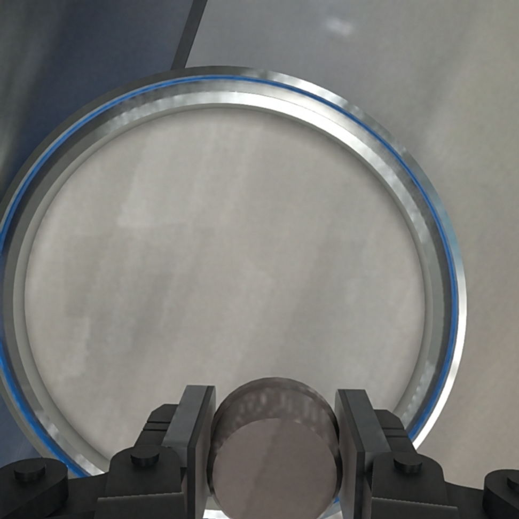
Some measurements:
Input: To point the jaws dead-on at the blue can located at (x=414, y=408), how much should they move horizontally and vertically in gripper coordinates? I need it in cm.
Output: 4.8 right; 2.0 down
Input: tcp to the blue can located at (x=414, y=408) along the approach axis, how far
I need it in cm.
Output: 6.5
